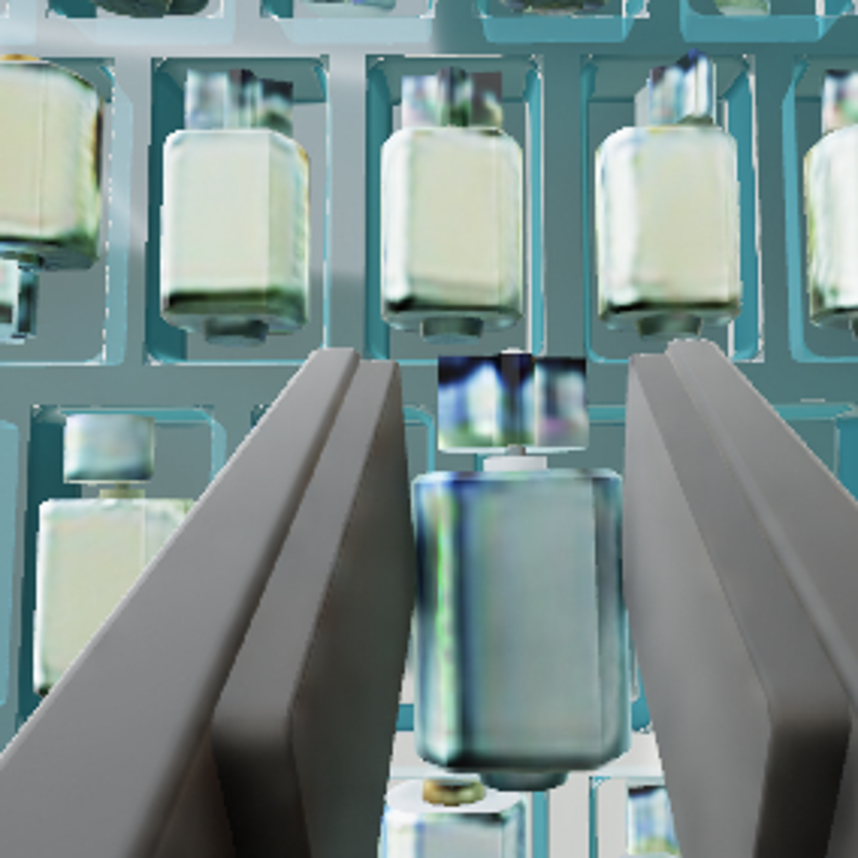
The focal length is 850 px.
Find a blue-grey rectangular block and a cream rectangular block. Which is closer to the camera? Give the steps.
Blue-grey rectangular block: pixel (506, 542), depth ≈ 7.3 cm
Cream rectangular block: pixel (457, 282), depth ≈ 11.4 cm
Comparison: 7.3 < 11.4
Closer to the camera: blue-grey rectangular block
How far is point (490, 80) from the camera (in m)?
0.123
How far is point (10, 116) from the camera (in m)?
0.115
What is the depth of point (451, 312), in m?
0.115
